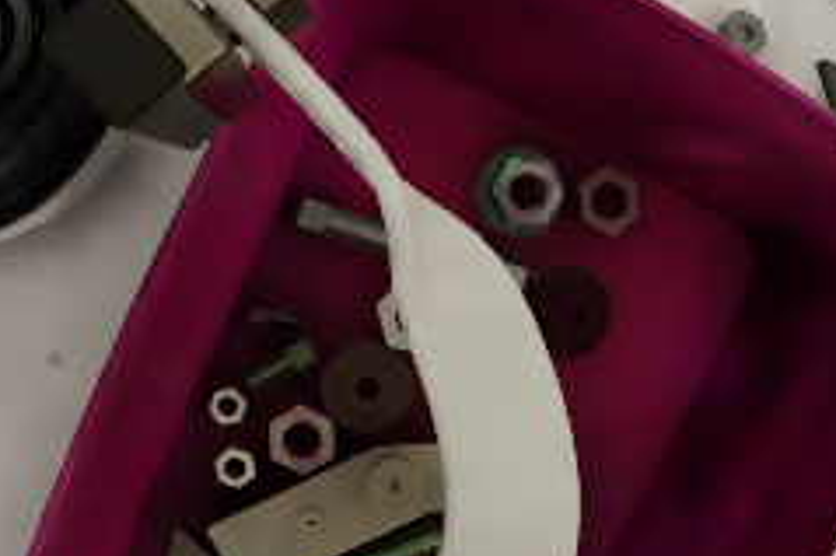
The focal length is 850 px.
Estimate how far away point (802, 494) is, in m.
0.155
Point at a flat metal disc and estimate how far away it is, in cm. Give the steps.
Position in the image: (400, 389)
Opposite edges: (322, 386), (412, 386)
Size in the image = 412 - 322 = 90 px
Real size: about 2.1 cm
Distance = focal length * real size / size in the image = 850 * 2.1 / 90 = 19.8 cm
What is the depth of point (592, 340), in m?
0.199
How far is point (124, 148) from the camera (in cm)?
19.9
